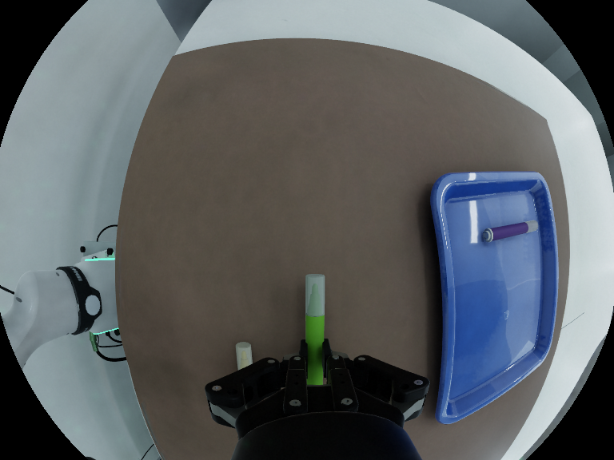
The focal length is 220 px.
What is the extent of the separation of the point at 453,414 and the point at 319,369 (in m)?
0.218

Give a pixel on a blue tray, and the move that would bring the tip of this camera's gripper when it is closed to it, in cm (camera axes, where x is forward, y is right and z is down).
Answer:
[506,329], offset (1.4, 27.6, 3.2)

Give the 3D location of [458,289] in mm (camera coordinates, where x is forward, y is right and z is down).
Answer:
(204, 174, 69)

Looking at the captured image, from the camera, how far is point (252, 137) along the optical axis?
22.6 centimetres

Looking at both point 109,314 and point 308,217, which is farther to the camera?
point 109,314

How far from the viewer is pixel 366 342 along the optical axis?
0.671ft

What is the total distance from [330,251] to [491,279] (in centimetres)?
21.5

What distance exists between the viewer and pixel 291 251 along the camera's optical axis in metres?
0.214

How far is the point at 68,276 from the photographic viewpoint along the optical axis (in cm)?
19.3

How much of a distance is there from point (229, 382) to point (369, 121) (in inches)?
10.87

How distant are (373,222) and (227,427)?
0.323 m

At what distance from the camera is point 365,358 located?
132 millimetres

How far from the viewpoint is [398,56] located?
23.8cm

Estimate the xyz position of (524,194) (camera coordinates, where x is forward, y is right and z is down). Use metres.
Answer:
(0.213, 0.333, -0.054)

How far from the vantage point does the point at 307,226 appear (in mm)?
216

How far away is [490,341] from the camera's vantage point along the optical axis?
0.641 ft

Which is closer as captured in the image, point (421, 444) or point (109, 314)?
point (421, 444)

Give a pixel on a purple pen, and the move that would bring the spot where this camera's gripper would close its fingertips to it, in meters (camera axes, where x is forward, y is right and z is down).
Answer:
(495, 231), offset (0.012, 0.218, -0.107)

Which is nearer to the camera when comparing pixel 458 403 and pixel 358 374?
pixel 358 374
